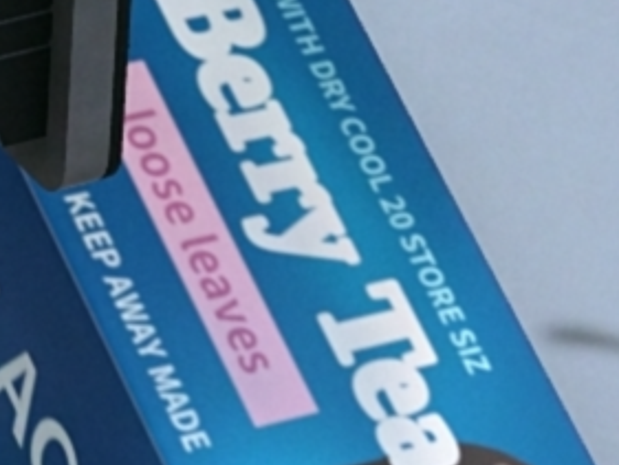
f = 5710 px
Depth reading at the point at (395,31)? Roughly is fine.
73 cm
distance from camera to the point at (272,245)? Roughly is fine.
65 cm
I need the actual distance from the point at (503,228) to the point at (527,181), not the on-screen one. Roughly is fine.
1 cm
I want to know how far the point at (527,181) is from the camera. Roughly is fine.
72 cm
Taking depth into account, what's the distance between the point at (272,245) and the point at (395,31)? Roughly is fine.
9 cm
